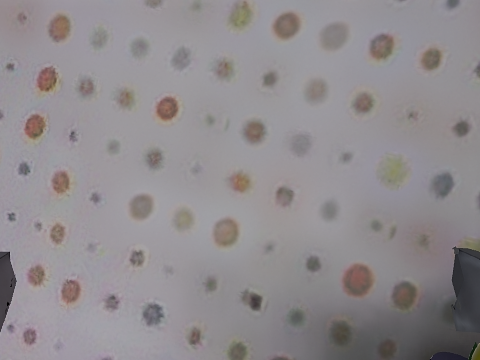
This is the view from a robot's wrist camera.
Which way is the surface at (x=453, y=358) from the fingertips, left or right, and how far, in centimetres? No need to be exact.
right: 8
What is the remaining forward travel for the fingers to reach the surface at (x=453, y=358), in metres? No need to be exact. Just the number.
0.11
